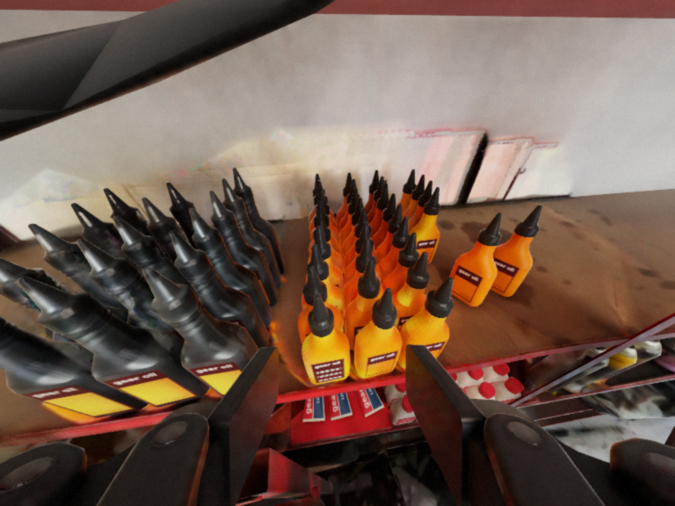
Along the camera's viewing axis, the black bottle near (235, 348) is 19.5 cm out.
A string stretched from the black bottle near (235, 348) to point (519, 244) would measure 40.3 cm.
Relative to the camera, point (519, 244) sits at a depth of 31.1 cm.
The camera sees point (105, 377) at a depth of 18.3 cm.
In the depth comparison of point (80, 107) and point (193, 368), the closer one is point (80, 107).
Between point (244, 187) and point (99, 445), the one that comes first in depth is point (244, 187).
The distance from the camera to point (565, 447) is 4.2 cm.
The real-world distance between point (80, 107) and point (105, 377) is approximately 27.3 cm.
